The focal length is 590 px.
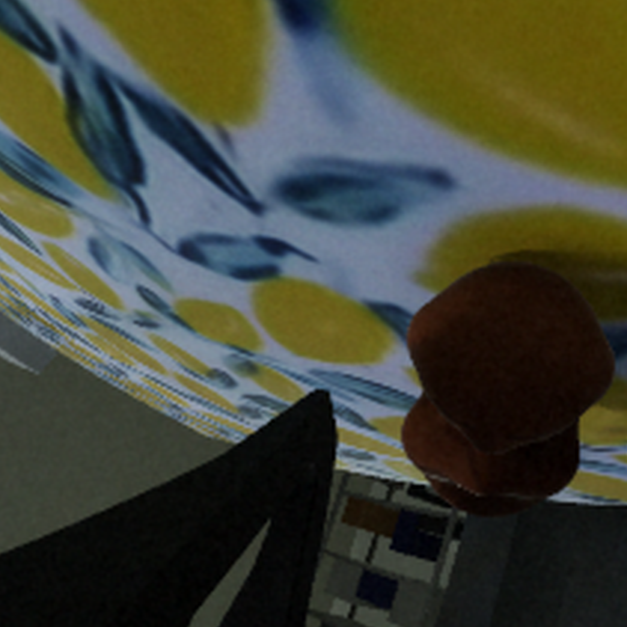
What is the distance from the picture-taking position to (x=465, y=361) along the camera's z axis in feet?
0.268

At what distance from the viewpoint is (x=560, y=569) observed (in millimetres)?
372

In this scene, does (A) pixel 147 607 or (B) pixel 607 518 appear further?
(B) pixel 607 518

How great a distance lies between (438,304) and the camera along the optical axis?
0.089m

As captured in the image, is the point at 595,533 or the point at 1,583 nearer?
the point at 1,583

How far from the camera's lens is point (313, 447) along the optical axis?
0.103m

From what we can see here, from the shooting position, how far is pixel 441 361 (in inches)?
3.35

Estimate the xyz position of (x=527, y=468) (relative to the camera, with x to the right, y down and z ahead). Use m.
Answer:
(0.036, 0.029, 0.100)

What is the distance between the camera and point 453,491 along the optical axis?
0.119 m

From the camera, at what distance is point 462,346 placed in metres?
0.082

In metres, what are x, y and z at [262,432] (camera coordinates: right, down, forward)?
(-0.008, 0.019, 0.093)

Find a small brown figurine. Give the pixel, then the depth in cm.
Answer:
(548,349), 7.7 cm

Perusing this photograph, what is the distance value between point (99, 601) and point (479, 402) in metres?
0.056

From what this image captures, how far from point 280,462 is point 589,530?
0.958 ft

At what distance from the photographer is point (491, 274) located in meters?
0.085

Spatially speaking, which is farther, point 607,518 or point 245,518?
point 607,518

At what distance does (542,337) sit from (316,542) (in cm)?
5.7

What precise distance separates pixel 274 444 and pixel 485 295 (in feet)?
0.126
